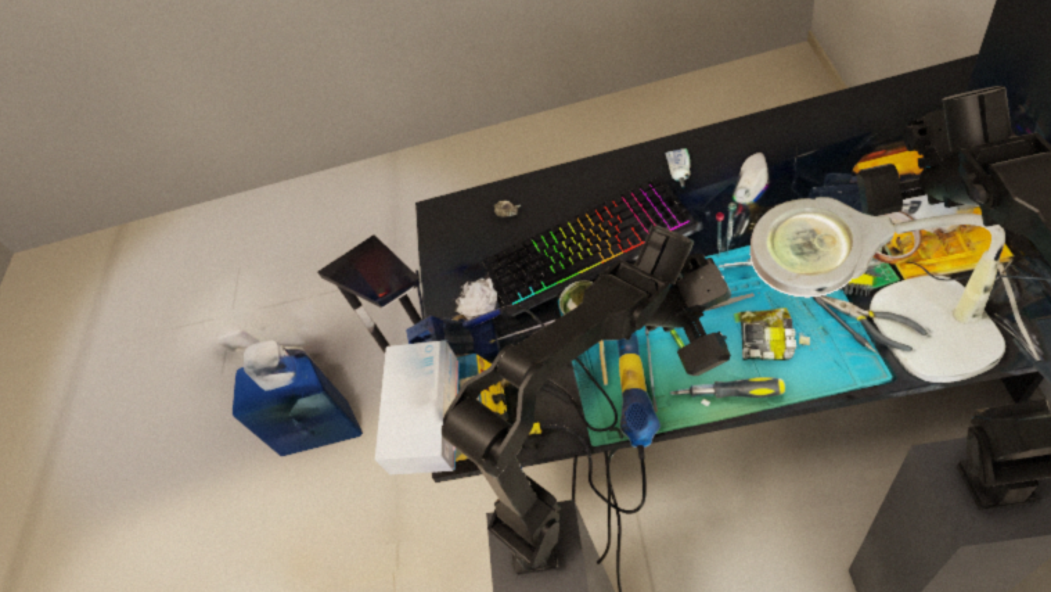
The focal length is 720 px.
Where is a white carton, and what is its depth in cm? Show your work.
Location: (417, 436)
Edge pixels: (414, 472), (420, 342)
Size in pixels = sqrt((420 - 414)^2 + (472 - 342)^2) = 130 px
Physical size: about 20.1 cm
Distance = focal length * physical size / size in pixels = 720 * 20.1 / 130 = 111.3 cm
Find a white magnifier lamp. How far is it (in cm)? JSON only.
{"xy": [817, 230], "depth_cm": 90.8}
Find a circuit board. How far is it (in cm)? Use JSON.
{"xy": [758, 333], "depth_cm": 116.5}
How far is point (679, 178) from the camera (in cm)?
139.5
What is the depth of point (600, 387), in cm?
118.2
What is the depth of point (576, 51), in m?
2.429
